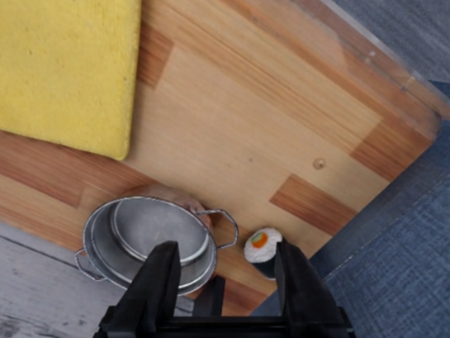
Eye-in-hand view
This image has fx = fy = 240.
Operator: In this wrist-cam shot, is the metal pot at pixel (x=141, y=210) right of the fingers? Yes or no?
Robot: No.
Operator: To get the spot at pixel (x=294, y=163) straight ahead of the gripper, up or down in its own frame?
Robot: up
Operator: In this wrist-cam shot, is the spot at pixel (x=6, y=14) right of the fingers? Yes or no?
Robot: No.
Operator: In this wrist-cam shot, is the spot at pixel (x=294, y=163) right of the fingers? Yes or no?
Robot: Yes.
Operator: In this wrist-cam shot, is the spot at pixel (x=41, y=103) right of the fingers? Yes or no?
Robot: No.
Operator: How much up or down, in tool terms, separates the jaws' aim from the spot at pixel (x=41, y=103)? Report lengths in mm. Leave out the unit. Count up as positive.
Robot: 74
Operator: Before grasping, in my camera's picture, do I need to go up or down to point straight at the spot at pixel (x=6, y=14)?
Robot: up
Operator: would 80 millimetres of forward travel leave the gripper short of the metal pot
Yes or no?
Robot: No.
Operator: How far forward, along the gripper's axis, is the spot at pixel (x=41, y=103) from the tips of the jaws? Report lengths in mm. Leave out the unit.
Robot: 56
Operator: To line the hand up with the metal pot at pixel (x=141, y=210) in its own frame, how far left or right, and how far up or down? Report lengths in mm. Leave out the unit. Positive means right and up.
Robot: -70, -11
